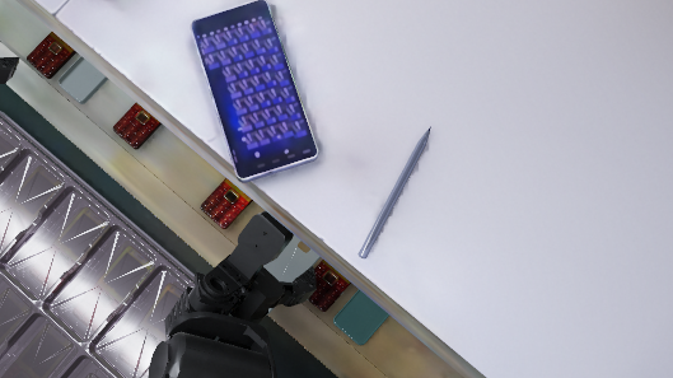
For a two-finger grasp, how wide is the smartphone seen at (253,46)? Reply in plain English.
To fit around the smartphone seen at (253,46), the fingers should spread 8.0 cm.

Which object lies further away from the lens, the plastic tray seen at (38,280) or the smartphone seen at (253,46)? Reply in plain English.
Measured from the camera, the farther of the plastic tray seen at (38,280) and the smartphone seen at (253,46) is the plastic tray.

Depth estimate for the grey pen seen at (402,181), please. Reply in plain English.
The grey pen seen at (402,181) lies at roughly 62.2 cm from the camera.

